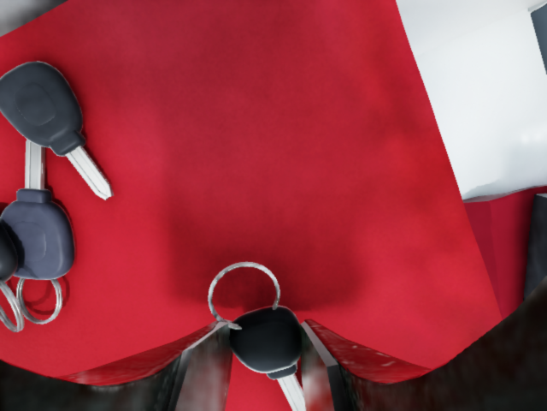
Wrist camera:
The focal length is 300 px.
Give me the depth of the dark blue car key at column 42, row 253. 12.2 cm
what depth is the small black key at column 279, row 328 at 10.1 cm
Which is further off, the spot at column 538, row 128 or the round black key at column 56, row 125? the spot at column 538, row 128
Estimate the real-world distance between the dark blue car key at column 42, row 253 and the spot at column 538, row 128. 89.3 cm
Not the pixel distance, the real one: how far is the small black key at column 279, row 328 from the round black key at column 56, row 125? 11.2 cm
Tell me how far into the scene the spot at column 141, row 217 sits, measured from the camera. 12.5 cm
